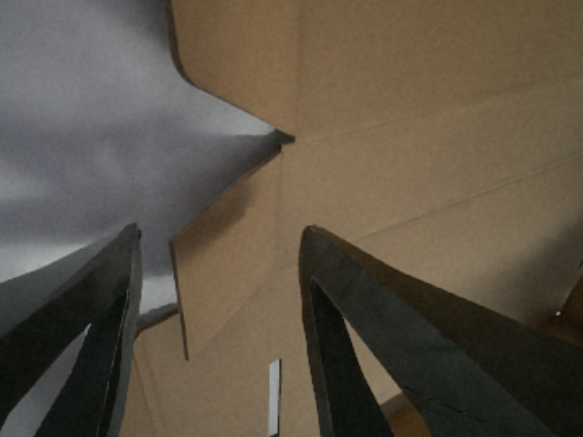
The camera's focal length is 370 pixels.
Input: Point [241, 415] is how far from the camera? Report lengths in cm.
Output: Approximately 16.5 centimetres.
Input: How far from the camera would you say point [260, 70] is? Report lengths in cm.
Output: Its depth is about 8.5 centimetres.
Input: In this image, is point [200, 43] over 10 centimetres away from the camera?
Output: no
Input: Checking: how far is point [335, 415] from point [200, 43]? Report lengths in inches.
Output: Straight line: 2.9 inches.
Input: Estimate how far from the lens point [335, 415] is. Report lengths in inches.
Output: Roughly 2.8 inches from the viewpoint.
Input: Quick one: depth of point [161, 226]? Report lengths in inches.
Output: 4.0 inches from the camera.
